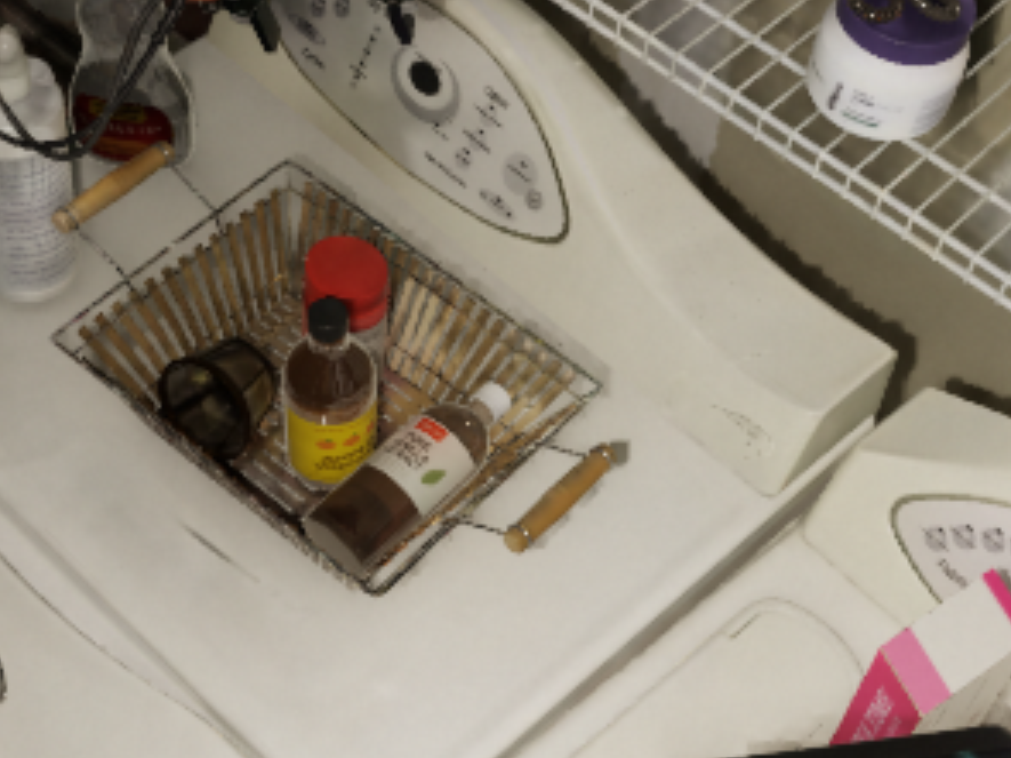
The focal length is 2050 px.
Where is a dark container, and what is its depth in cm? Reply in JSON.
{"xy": [227, 413], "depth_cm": 159.5}
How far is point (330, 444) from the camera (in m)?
1.498
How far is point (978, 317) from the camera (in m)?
1.855
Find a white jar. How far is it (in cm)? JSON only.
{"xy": [851, 80], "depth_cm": 135.5}
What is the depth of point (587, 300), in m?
1.652
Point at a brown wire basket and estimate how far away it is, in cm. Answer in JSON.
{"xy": [570, 485], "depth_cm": 141.5}
